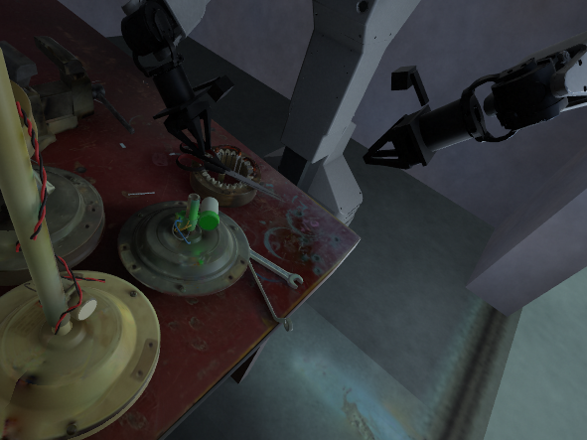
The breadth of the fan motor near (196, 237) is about 8.0 in.
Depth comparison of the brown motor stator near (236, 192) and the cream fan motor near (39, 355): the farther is the brown motor stator.
